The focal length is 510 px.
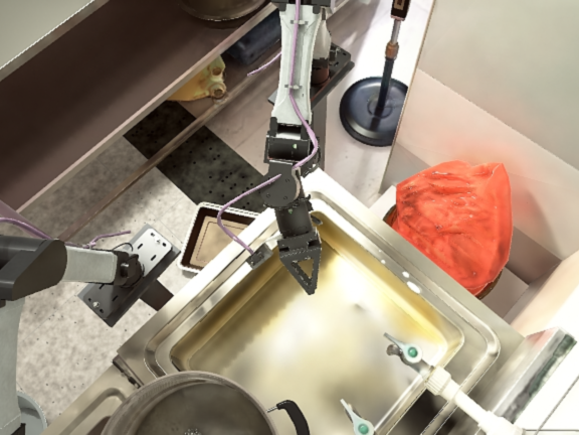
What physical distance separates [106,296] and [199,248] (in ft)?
3.348

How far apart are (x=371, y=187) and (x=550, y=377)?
1.350 m

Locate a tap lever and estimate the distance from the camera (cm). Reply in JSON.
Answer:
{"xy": [359, 429], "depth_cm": 73.9}

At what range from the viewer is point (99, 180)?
2.221 metres

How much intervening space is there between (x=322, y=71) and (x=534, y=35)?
17.92 inches

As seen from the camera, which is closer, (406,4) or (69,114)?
(406,4)

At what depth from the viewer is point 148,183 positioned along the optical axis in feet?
7.230

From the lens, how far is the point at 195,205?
7.066 feet

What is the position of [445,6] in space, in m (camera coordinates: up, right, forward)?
(0.490, 0.363, 1.197)

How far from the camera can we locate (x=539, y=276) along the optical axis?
71.06 inches

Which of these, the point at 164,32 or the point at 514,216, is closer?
the point at 514,216

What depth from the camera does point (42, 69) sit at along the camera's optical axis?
75.36 inches

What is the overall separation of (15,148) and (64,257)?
4.256ft

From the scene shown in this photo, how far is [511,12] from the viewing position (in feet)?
3.585

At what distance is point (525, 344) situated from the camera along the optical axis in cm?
97.6

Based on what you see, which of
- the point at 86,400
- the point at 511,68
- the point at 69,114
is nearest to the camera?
the point at 86,400

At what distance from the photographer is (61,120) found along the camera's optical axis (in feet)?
5.984

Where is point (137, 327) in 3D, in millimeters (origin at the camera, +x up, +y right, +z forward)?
(-425, -589, 1969)
